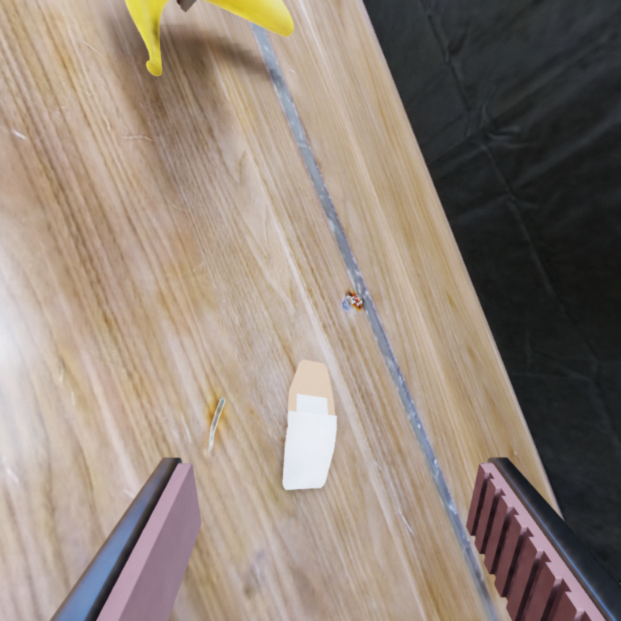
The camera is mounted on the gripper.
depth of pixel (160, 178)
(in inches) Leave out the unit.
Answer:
9.4
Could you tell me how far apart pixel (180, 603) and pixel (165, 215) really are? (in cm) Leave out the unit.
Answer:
25.6
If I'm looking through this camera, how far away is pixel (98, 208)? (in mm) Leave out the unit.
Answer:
209
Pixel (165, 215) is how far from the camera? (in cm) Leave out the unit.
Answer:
23.5
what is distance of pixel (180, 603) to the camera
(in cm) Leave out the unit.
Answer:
18.6
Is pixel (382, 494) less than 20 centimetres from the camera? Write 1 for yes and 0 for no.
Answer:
0
